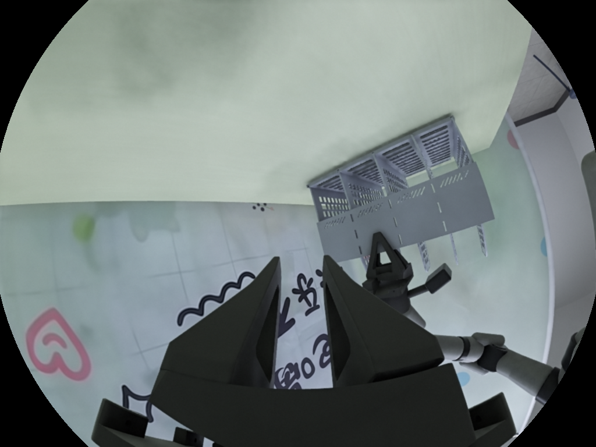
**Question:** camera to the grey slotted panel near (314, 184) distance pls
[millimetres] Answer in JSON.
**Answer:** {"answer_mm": 438}

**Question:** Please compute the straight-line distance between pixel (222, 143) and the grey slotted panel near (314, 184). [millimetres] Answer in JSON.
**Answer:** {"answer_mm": 241}

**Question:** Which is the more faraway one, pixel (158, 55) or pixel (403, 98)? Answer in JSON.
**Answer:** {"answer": "pixel (403, 98)"}

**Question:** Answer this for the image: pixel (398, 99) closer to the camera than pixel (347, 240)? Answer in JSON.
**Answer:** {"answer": true}

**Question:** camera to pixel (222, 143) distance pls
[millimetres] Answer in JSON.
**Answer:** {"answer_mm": 233}

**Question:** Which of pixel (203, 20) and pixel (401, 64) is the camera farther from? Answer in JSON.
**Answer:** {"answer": "pixel (401, 64)"}

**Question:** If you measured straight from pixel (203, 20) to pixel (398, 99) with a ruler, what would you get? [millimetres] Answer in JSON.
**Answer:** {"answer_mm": 228}

